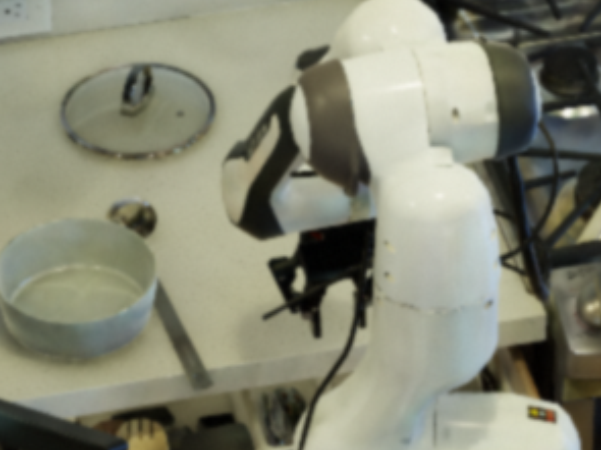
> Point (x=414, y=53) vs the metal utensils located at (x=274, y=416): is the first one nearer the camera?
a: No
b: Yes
b
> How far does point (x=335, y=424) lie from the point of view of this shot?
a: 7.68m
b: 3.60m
b
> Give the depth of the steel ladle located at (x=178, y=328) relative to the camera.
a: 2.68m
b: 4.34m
b
